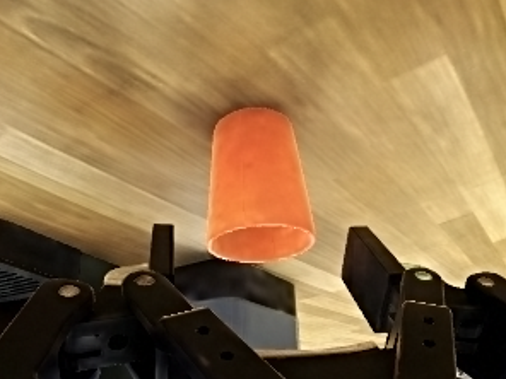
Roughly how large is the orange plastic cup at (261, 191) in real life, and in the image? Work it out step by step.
True size ≈ 6.3 cm
Opposite edges: (261, 107), (261, 262)
Size in the image = 262 - 107 = 155 px
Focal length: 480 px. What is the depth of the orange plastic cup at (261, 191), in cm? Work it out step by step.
Depth = focal length × true size / size in the image = 480 × 6.3 / 155 = 19.5 cm
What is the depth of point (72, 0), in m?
0.141
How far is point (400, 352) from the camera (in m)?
0.083
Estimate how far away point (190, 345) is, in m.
0.085
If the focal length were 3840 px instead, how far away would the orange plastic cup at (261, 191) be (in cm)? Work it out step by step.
Depth = focal length × true size / size in the image = 3840 × 6.3 / 155 = 156.1 cm
